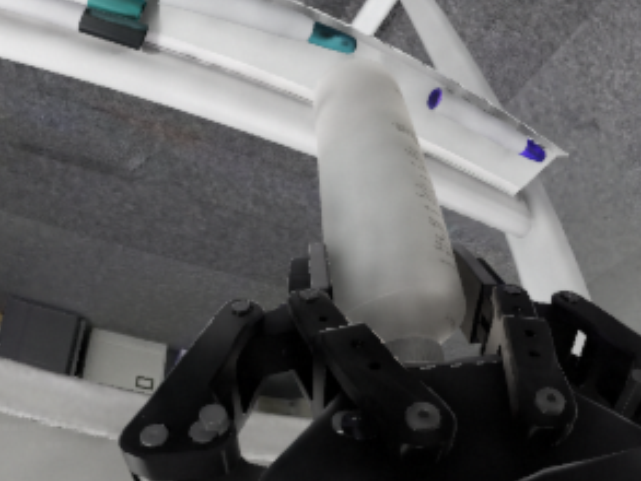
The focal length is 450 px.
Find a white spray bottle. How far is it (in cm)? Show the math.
Pixel: (366, 114)
Edge pixels: (321, 221), (435, 190)
Span in pixels = sqrt((435 - 321)^2 + (221 - 190)^2) = 118 px
Real span: about 4.5 cm
Distance = focal length * real span / span in pixels = 450 * 4.5 / 118 = 17.2 cm
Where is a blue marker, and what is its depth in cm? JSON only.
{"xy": [438, 103], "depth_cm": 28.1}
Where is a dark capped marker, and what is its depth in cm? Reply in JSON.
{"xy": [38, 3], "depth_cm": 21.1}
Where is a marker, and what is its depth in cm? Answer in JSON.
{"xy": [230, 9], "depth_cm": 22.7}
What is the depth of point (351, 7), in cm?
97.8
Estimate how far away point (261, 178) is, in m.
1.445
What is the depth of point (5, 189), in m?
1.435
